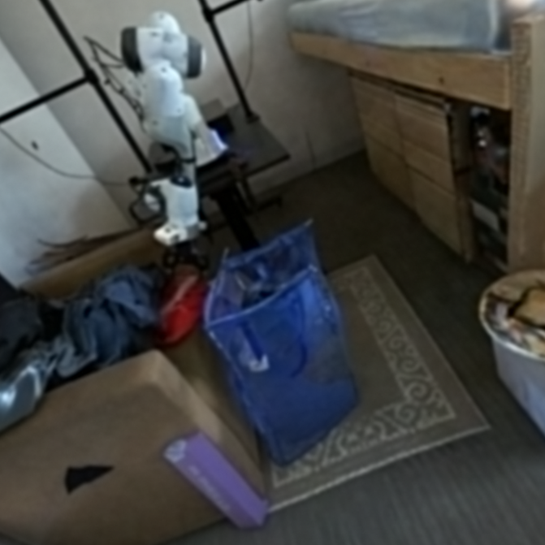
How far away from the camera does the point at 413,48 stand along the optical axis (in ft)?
3.504

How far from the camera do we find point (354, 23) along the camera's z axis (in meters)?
1.388

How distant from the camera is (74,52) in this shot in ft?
4.772

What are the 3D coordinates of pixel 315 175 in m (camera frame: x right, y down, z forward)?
(0.335, -0.753, 2.881)

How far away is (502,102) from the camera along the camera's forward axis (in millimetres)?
808

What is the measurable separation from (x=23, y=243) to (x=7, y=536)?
111.6cm

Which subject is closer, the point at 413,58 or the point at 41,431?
the point at 41,431

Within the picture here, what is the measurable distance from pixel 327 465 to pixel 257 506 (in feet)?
0.797

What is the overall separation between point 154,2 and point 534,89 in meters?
2.301

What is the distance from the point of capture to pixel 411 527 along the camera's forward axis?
1019 millimetres

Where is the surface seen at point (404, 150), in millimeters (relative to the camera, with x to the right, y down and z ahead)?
(605, -560, 1695)

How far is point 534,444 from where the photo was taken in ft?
3.440

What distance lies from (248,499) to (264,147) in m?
1.216

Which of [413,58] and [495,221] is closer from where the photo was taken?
[413,58]

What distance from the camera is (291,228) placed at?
2.409 meters

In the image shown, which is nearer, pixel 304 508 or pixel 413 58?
pixel 413 58

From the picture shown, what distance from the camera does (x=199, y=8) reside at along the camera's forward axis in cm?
227.6
